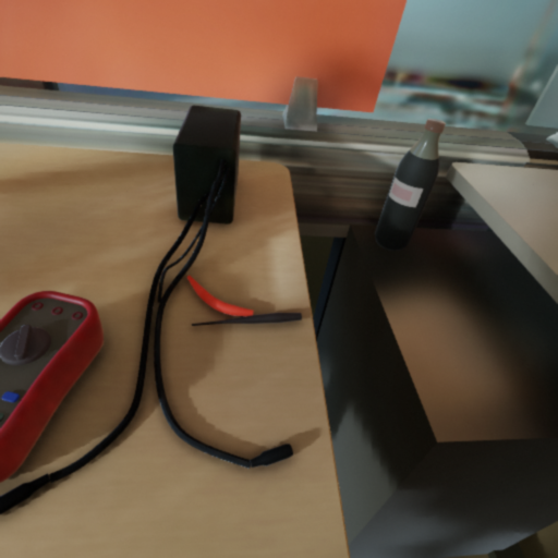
Q: Which lies at the greater depth: the black tapered rod at [291, 317] or the surface at [12, 231]?
A: the surface at [12, 231]
Q: Using depth, how far is the surface at [172, 520] from the red curved rod at [214, 302] (metres)?
A: 0.190 meters
Q: At what distance from the camera does the red curved rod at [214, 302] appear (metres)?
A: 0.382 meters
Q: Not the pixel distance, the real one: how far is the surface at [47, 437] from the black tapered rod at [291, 317] (metres)?
A: 0.222 meters
Q: Estimate the distance between the camera and the surface at [132, 351]. Report lengths in metres.
A: 0.339 meters
